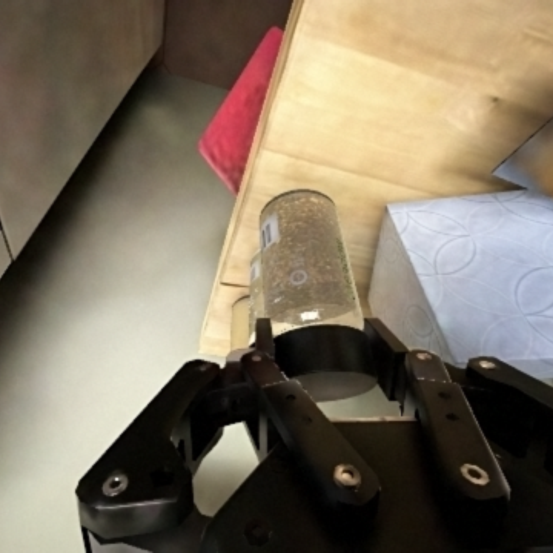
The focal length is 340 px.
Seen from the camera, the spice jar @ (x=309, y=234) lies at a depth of 17.4 centimetres.
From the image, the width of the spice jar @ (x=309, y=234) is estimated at 4.5 centimetres.
